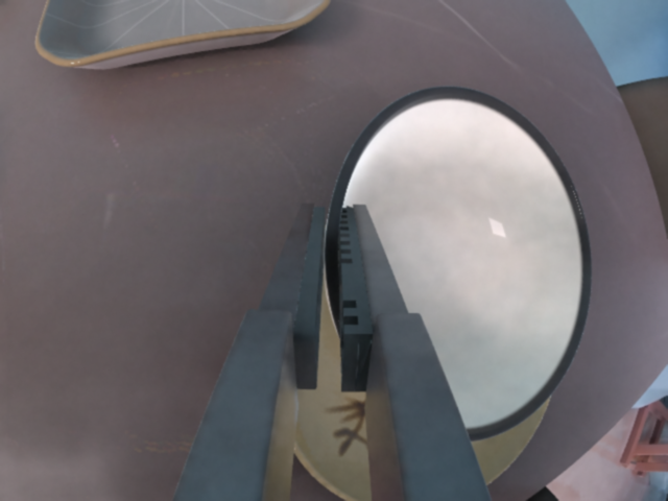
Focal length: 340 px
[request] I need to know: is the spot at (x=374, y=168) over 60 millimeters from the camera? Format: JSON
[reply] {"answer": true}
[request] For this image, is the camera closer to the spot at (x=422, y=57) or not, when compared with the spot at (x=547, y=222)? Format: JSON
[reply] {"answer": false}
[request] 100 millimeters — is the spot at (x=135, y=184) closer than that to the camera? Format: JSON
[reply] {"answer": false}
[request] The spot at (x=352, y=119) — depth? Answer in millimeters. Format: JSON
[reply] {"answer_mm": 212}
